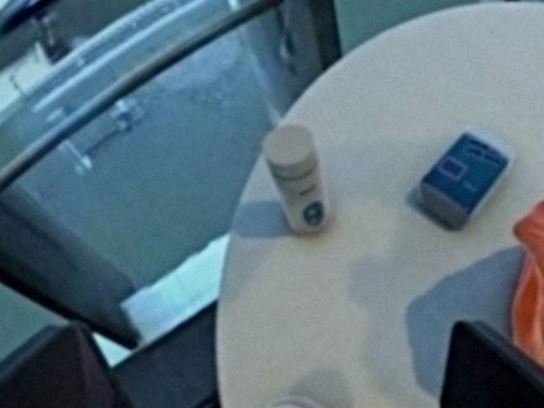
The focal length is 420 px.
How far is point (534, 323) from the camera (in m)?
0.268
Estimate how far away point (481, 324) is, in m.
0.068
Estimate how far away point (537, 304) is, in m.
0.273
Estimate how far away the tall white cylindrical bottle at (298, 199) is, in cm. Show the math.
Real size ≈ 4.1 cm
Edge pixels: (282, 204), (326, 191)
Size in the image = √((326 - 282)² + (204 - 191)²) = 46 px
Distance = focal length × real size / size in the image = 420 × 4.1 / 46 = 37.4 cm
